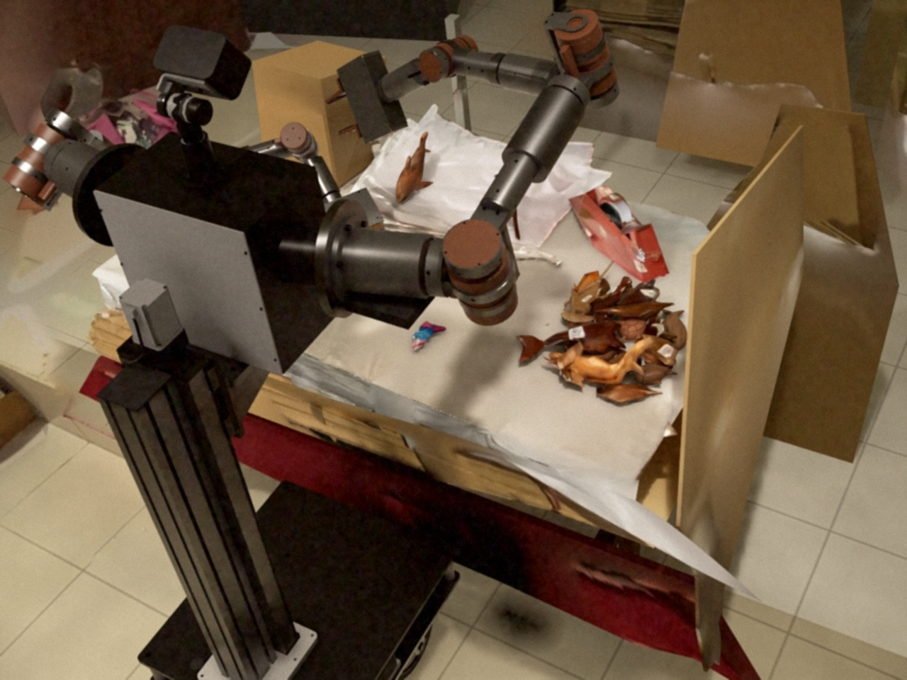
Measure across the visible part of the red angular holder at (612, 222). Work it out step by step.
Actual size ≈ 10.3 cm
Edge pixels: (603, 253), (636, 218)
Apparent size = √((636 - 603)² + (253 - 218)²) = 48 px
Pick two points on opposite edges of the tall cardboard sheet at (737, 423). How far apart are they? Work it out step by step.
Actual size ≈ 76.4 cm
Edge pixels: (729, 568), (752, 182)
Apparent size = √((752 - 729)² + (568 - 182)²) = 387 px
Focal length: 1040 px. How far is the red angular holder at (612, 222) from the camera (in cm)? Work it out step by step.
Depth = focal length · actual size / apparent size = 1040 · 10.3 / 48 = 223.2 cm
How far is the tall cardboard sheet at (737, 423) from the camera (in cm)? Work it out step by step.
Depth = focal length · actual size / apparent size = 1040 · 76.4 / 387 = 205.3 cm
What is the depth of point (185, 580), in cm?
183.9
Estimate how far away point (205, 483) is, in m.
1.70
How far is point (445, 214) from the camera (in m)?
2.38
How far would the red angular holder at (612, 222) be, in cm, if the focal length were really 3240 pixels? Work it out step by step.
Depth = focal length · actual size / apparent size = 3240 · 10.3 / 48 = 695.2 cm
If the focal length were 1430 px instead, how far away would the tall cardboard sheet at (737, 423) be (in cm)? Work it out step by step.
Depth = focal length · actual size / apparent size = 1430 · 76.4 / 387 = 282.3 cm
